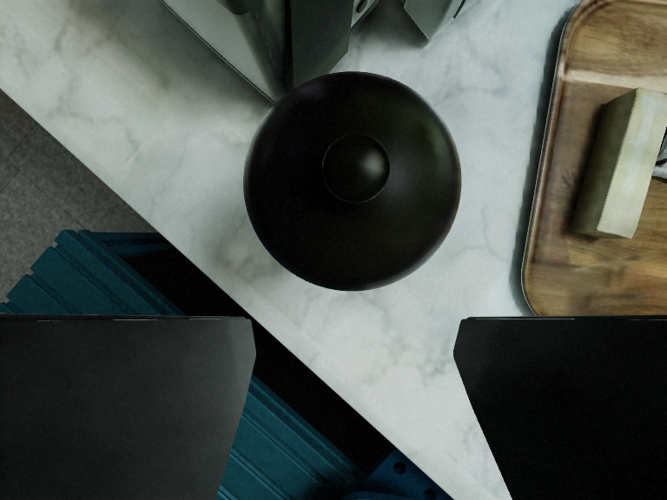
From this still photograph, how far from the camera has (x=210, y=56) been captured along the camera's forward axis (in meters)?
0.33

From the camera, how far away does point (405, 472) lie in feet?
1.37

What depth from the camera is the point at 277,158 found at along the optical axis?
146mm

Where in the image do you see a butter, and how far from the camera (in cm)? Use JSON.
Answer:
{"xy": [630, 143], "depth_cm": 28.7}

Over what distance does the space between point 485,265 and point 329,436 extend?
0.32 metres

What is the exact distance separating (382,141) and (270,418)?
390mm

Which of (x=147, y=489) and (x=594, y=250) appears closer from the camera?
(x=147, y=489)

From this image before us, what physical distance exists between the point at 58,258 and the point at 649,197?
62.0 cm

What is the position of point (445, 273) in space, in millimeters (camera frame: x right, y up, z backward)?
(107, -22, -341)

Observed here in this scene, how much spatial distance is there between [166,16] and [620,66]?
414 mm

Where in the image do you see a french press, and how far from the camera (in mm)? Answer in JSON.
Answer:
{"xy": [335, 181], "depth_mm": 122}

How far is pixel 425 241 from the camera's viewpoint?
151mm

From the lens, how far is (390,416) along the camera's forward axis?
1.141 feet

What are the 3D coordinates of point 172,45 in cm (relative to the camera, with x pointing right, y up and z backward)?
(-15.0, 19.0, -33.4)

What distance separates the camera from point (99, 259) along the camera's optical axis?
1.397 feet

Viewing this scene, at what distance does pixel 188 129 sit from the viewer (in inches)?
13.29

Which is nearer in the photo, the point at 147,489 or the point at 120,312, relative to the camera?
the point at 147,489

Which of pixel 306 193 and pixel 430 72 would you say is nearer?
pixel 306 193

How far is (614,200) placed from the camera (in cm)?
28.9
